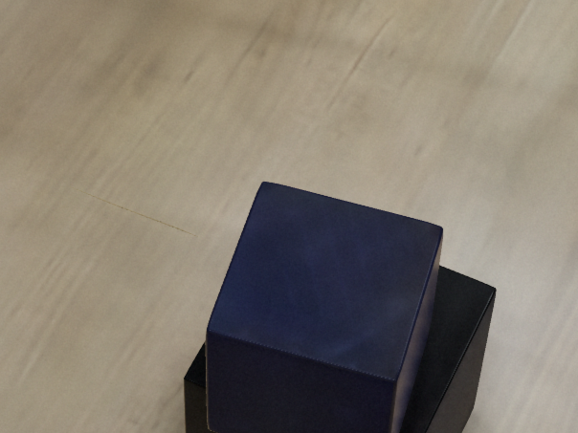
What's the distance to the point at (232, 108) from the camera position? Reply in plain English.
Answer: The camera is separated from the point at (232, 108) by 0.706 metres.
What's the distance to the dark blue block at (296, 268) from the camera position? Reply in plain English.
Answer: The camera is separated from the dark blue block at (296, 268) by 0.525 metres.
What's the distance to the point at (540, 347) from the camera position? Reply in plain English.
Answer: The camera is separated from the point at (540, 347) by 0.653 metres.
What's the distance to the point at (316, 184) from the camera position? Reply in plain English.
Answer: The camera is separated from the point at (316, 184) by 0.688 metres.
